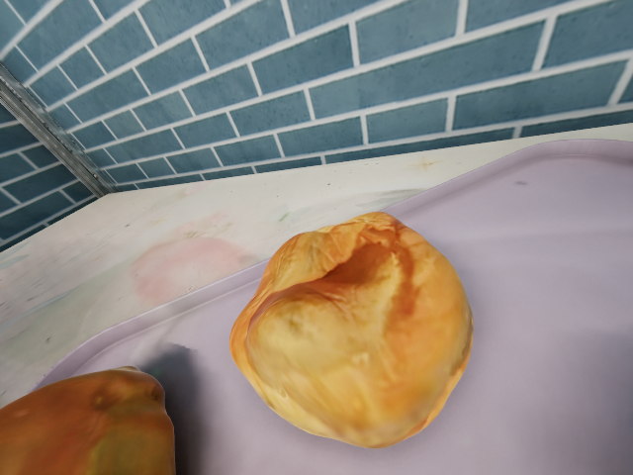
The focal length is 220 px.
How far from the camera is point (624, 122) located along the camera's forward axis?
19.7 cm

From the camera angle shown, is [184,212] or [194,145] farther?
[194,145]

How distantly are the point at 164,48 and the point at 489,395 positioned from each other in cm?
43.9

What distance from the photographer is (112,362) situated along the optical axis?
12.7 cm

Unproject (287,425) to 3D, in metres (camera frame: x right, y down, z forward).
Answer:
(-0.011, 0.072, 0.083)

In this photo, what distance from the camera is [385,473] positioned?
68 millimetres

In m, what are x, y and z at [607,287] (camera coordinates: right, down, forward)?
(0.121, 0.021, 0.090)

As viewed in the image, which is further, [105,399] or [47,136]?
[47,136]

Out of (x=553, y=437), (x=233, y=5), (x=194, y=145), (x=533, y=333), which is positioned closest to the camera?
(x=553, y=437)

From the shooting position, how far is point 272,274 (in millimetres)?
89

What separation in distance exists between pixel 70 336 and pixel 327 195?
232mm

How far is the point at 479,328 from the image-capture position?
9.1 cm

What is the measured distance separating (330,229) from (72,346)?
0.201 metres

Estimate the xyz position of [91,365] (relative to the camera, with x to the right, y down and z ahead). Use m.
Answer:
(-0.134, 0.076, 0.129)

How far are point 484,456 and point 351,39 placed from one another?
30.2 centimetres

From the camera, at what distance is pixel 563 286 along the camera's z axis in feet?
0.311

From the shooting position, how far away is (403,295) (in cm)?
6.3

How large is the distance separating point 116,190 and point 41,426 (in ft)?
2.066

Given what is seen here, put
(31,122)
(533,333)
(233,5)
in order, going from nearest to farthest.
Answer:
(533,333), (233,5), (31,122)

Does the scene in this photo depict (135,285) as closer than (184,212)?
Yes

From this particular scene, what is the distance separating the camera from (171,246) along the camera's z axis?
224 mm

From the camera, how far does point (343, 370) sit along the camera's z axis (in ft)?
0.174

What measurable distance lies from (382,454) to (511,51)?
0.981 feet
